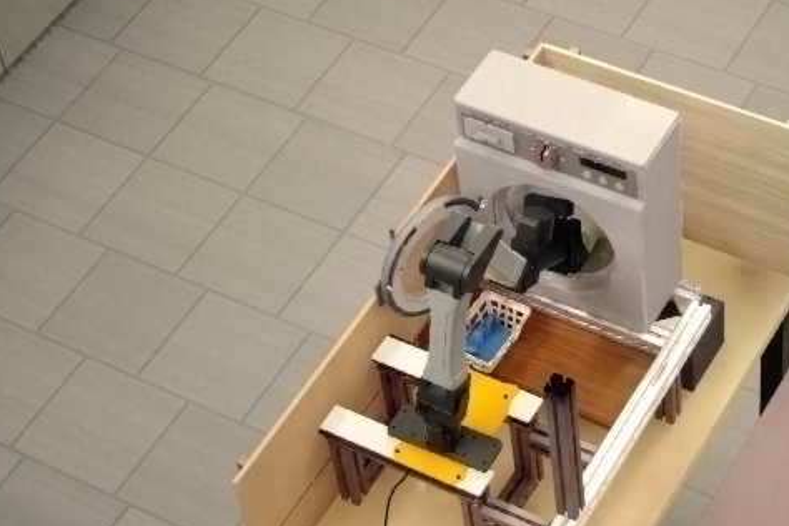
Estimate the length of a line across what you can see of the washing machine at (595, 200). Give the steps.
Physical size ≈ 43.3 cm
Edge pixels: (456, 153), (682, 230)
Size in pixels = √((682 - 456)² + (230 - 153)²) = 239 px
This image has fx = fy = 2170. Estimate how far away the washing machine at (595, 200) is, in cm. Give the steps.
Depth = focal length · physical size / size in pixels = 2170 · 43.3 / 239 = 393.1 cm
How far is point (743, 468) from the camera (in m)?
3.976
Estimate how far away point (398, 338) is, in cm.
395.4
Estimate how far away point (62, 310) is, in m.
5.344
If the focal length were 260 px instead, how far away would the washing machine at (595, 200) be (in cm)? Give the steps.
Depth = focal length · physical size / size in pixels = 260 · 43.3 / 239 = 47.1 cm
